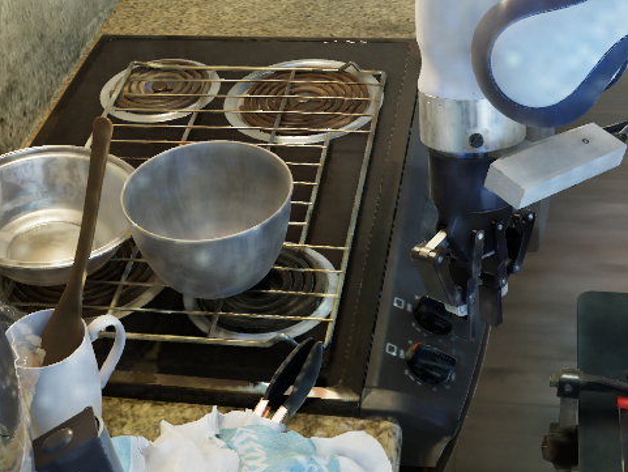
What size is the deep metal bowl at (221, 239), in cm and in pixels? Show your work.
Real size ≈ 19.2 cm
Opposite edges: (135, 244), (292, 192)
Size in pixels = √((292 - 135)² + (244 - 192)²) = 165 px
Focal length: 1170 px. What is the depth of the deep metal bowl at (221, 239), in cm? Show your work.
Depth = focal length × real size / size in pixels = 1170 × 19.2 / 165 = 136.1 cm
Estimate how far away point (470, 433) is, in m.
2.317
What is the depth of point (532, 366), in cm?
244.9
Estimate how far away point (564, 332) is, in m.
2.522
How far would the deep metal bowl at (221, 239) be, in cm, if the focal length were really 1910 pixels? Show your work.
Depth = focal length × real size / size in pixels = 1910 × 19.2 / 165 = 222.3 cm
